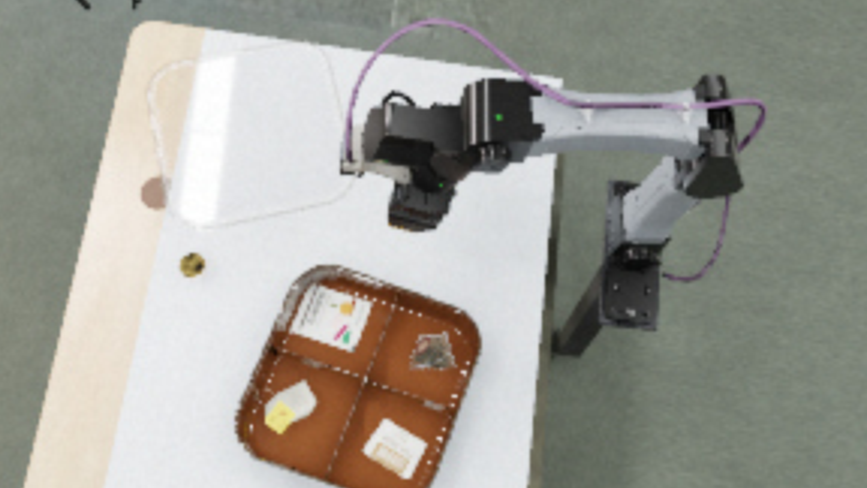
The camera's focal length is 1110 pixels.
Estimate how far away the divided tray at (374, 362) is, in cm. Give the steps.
Real size ≈ 26.3 cm
Edge pixels: (321, 484), (393, 283)
Size in the image = √((393 − 321)² + (484 − 283)²) = 214 px
Distance = focal length × real size / size in the image = 1110 × 26.3 / 214 = 136.4 cm
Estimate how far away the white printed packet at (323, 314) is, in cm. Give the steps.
Real size ≈ 8.6 cm
Edge pixels: (301, 307), (364, 328)
Size in the image = √((364 − 301)² + (328 − 307)²) = 66 px
Distance = focal length × real size / size in the image = 1110 × 8.6 / 66 = 144.6 cm
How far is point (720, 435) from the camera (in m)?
2.09
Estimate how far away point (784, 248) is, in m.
2.24
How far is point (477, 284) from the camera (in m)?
1.51
